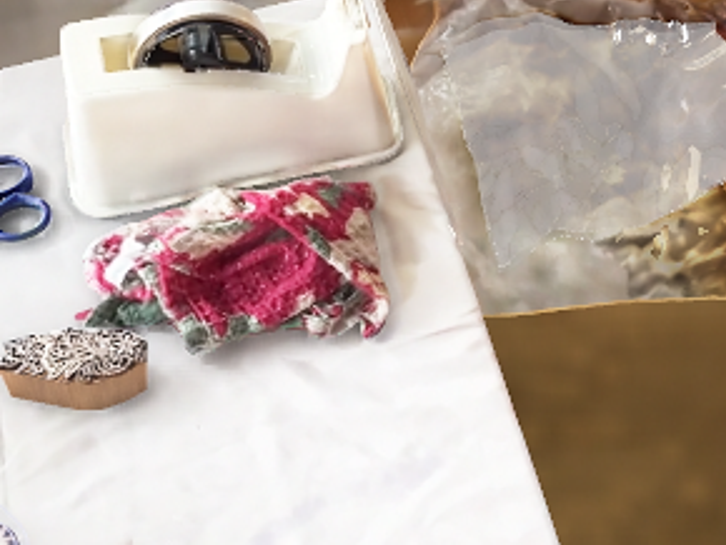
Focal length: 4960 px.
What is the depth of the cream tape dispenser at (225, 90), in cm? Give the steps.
True size ≈ 20.4 cm
Edge pixels: (65, 124), (377, 59)
Size in pixels = √((377 - 65)² + (124 - 59)²) = 319 px
Distance from the camera = focal length · true size / size in pixels = 4960 · 20.4 / 319 = 317.2 cm
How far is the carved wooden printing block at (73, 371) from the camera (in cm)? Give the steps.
True size ≈ 5.1 cm
Edge pixels: (73, 328), (73, 409)
Size in pixels = 409 - 328 = 81 px
Distance from the camera = focal length · true size / size in pixels = 4960 · 5.1 / 81 = 312.3 cm
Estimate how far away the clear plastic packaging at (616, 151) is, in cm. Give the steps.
True size ≈ 15.6 cm
Edge pixels: (575, 25), (641, 227)
Size in pixels = √((641 - 575)² + (227 - 25)²) = 213 px
Distance from the camera = focal length · true size / size in pixels = 4960 · 15.6 / 213 = 363.3 cm
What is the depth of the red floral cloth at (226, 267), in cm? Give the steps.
True size ≈ 19.0 cm
Edge pixels: (85, 281), (377, 254)
Size in pixels = √((377 - 85)² + (281 - 254)²) = 293 px
Distance from the camera = focal length · true size / size in pixels = 4960 · 19.0 / 293 = 321.6 cm
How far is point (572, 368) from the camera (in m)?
3.430
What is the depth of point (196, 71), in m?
3.191
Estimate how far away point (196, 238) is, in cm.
313.9
